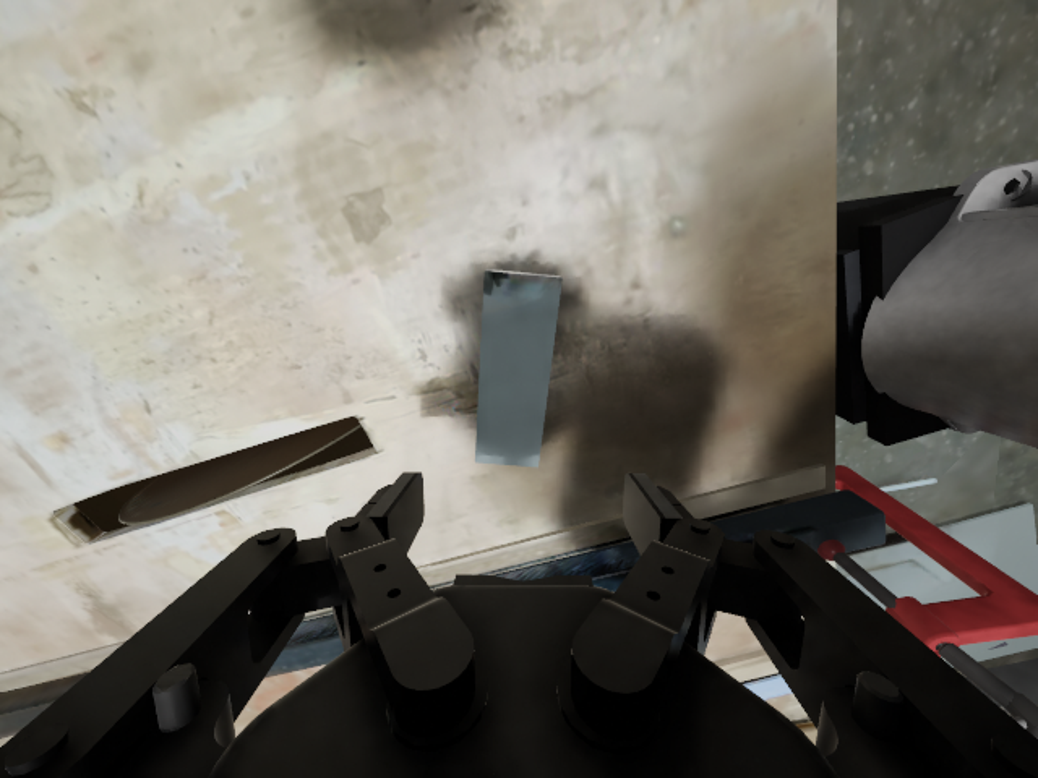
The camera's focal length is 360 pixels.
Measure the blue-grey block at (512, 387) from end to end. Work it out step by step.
True span ≈ 14.5 cm
Opposite edges: (505, 465), (523, 272)
Span in the image = √((523 − 505)² + (465 − 272)²) = 194 px
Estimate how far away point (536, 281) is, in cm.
23.4
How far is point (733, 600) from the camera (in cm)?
9.2
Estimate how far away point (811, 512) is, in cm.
30.3
